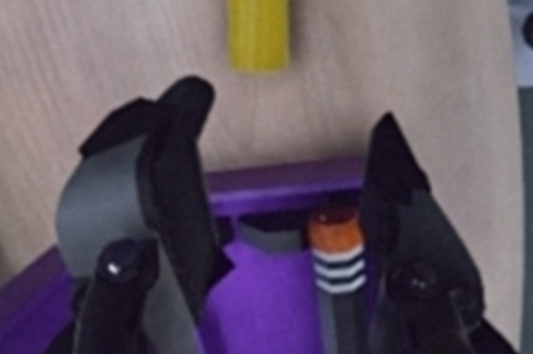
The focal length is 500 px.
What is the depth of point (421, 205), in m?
0.105
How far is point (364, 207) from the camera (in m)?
0.118
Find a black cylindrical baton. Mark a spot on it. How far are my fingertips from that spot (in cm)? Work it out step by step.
Where the fingertips would meet: at (291, 137), depth ≈ 13.2 cm
Black cylindrical baton: at (351, 337), depth ≈ 22.4 cm
Forward = object depth - fingertip depth = 22.4 - 13.2 = 9.2 cm
Right of the fingertips ≈ 3.0 cm
Down from the fingertips ≈ 8.3 cm
Straight-line distance = √(forward² + right² + down²) = √(9.2² + 3.0² + 8.3²) = 12.7 cm
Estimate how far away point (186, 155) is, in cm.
10.2
